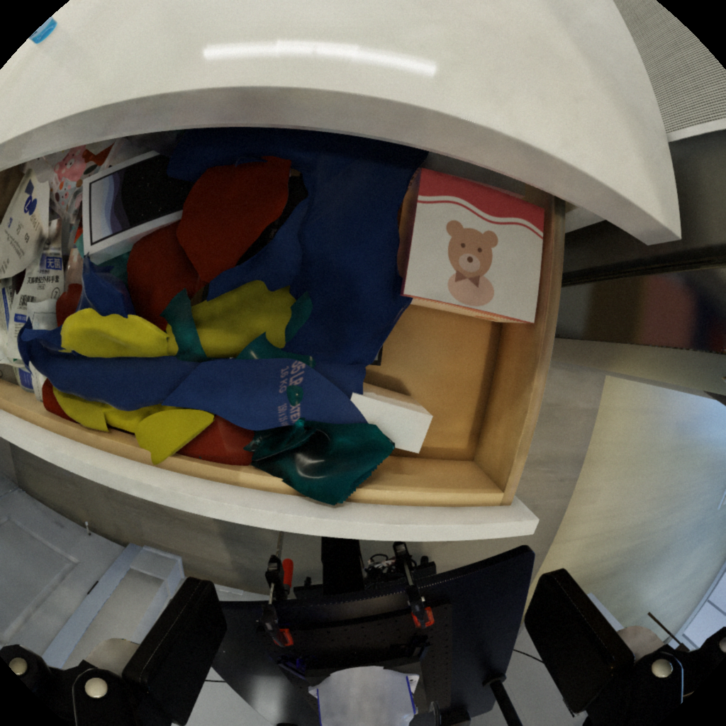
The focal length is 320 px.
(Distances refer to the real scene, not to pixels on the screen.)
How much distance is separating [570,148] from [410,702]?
660mm

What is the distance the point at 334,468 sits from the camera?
26.5 cm

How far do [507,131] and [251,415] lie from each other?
271 mm

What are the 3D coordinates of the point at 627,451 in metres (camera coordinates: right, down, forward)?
(1.419, 0.477, 1.267)

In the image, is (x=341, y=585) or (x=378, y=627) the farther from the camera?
(x=341, y=585)

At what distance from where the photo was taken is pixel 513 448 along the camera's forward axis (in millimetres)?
286

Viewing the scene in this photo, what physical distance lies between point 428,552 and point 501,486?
3.791ft

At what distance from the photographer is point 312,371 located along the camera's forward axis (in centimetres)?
26.0

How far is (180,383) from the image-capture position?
240 millimetres

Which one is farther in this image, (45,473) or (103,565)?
(45,473)

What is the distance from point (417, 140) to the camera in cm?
15.8

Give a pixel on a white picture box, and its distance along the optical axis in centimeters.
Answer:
(108, 233), 22.1 centimeters

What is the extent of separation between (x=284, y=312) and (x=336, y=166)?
13.6 centimetres

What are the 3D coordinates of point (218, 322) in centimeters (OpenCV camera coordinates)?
(-11.9, -3.3, 24.4)

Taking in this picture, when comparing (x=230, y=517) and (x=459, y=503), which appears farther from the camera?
(x=459, y=503)

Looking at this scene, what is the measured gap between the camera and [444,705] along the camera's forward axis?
43.8cm

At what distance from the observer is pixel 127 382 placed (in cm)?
23.4

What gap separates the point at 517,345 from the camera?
1.010ft

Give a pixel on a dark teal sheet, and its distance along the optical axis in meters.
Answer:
[342,466], 0.264 meters

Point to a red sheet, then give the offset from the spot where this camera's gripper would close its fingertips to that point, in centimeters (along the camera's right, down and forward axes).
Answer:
(214, 209), offset (-13.2, -19.8, 15.9)

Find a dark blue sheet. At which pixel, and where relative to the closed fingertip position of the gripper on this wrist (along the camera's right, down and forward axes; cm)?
[361,189], offset (-0.6, -21.3, 17.0)

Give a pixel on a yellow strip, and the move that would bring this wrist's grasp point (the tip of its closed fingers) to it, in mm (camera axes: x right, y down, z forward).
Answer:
(243, 323), offset (-101, -97, 170)

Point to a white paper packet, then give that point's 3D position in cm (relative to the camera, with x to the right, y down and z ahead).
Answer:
(18, 254), at (-43.7, -13.8, 21.9)
